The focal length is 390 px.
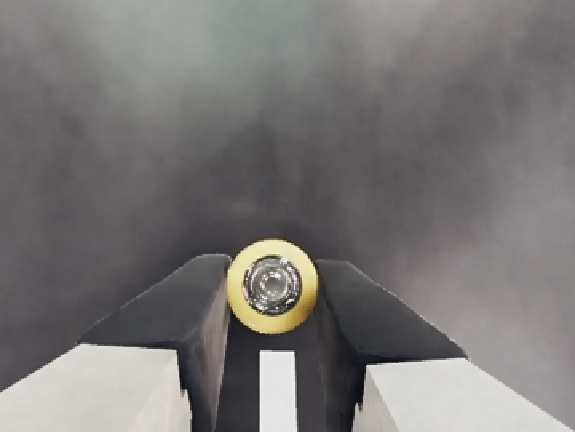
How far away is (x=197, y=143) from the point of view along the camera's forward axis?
121 millimetres

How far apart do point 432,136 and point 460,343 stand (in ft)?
0.201

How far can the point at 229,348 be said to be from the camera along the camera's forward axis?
0.344 feet

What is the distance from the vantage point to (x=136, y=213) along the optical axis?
0.373 ft

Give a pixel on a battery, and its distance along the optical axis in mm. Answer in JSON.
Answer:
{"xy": [285, 280], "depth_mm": 59}

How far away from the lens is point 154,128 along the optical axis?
121 millimetres

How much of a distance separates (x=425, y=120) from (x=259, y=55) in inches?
2.32

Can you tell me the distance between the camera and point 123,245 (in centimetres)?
11.1

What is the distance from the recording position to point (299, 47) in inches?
5.17

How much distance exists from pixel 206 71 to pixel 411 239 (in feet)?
0.277

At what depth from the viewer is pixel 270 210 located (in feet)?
0.379

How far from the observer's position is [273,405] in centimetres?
10.1

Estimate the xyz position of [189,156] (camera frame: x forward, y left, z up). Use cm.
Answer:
(11.9, 3.1, 1.9)

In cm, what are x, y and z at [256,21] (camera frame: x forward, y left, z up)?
(13.4, 1.1, 6.8)

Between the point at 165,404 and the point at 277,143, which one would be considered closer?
the point at 165,404

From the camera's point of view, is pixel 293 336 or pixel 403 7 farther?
pixel 403 7

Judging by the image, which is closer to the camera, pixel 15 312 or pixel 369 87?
pixel 15 312

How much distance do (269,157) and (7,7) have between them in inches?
4.32
